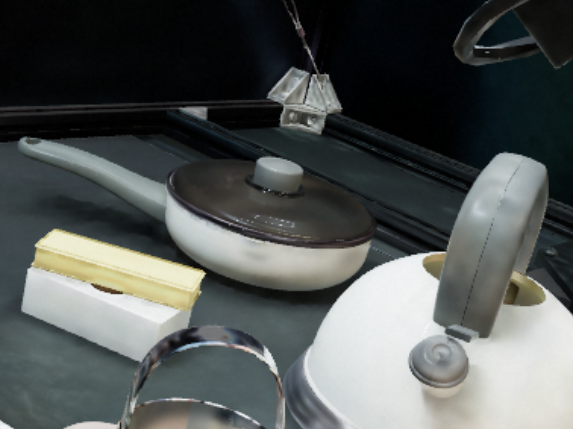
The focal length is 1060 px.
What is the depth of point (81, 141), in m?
0.769
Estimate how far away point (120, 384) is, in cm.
44.4
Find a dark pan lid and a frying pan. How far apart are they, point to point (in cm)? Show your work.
Dark pan lid: at (255, 187), depth ≈ 58.2 cm
Frying pan: at (146, 194), depth ≈ 59.6 cm
Offset across the image ≈ 6.0 cm
Depth offset = 59.6 - 58.2 = 1.4 cm
Total distance = √(offset across the image² + depth offset²) = √(6.0² + 1.4²) = 6.2 cm
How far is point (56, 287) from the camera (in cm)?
47.6
